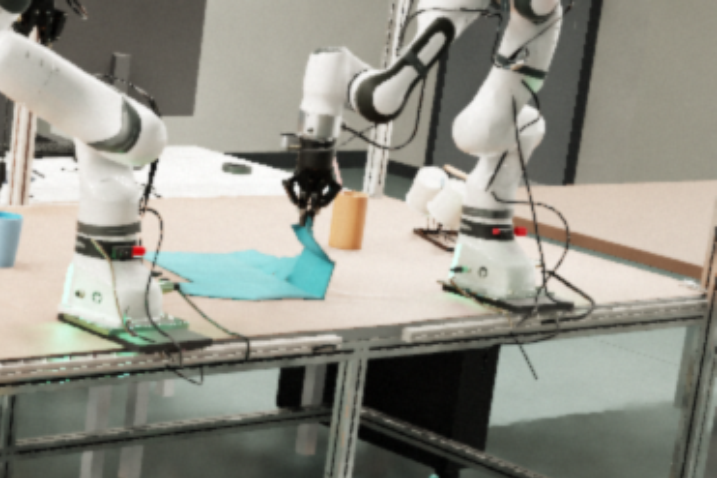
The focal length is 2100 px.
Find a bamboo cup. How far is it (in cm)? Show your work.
Pixel: (344, 213)
Edges: (344, 249), (352, 191)
Apparent size = sqrt((352 - 344)^2 + (249 - 191)^2) = 59 px
Real size: about 13.5 cm
Depth = focal length * real size / apparent size = 2100 * 13.5 / 59 = 480.5 cm
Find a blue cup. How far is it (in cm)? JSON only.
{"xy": [4, 248], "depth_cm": 422.7}
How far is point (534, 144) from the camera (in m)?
4.53
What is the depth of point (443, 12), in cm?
422.3
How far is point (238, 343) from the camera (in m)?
3.90
